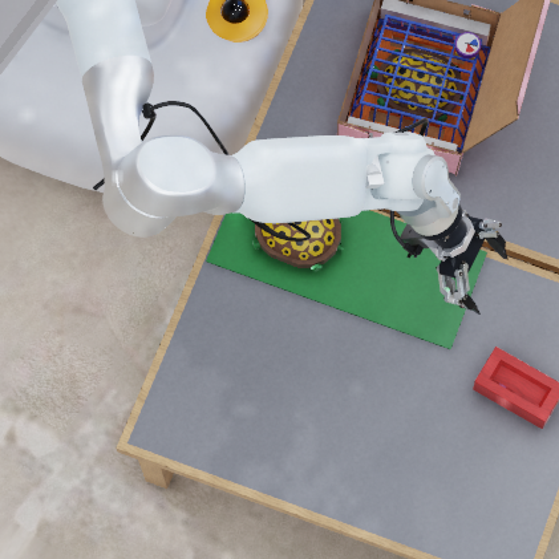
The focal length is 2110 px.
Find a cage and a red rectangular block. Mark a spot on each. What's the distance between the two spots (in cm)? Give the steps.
Cage: at (428, 27), depth ≈ 313.7 cm
Red rectangular block: at (509, 385), depth ≈ 300.6 cm
Offset across the image ≈ 54.1 cm
Depth offset = 313.7 − 300.6 = 13.1 cm
Straight-line distance = √(offset across the image² + depth offset²) = √(54.1² + 13.1²) = 55.7 cm
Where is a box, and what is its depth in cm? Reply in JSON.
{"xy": [518, 37], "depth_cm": 301.5}
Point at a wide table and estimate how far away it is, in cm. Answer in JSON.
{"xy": [336, 397], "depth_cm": 302.6}
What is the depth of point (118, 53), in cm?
254.4
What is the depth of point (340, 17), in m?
3.211
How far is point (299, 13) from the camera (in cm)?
332.0
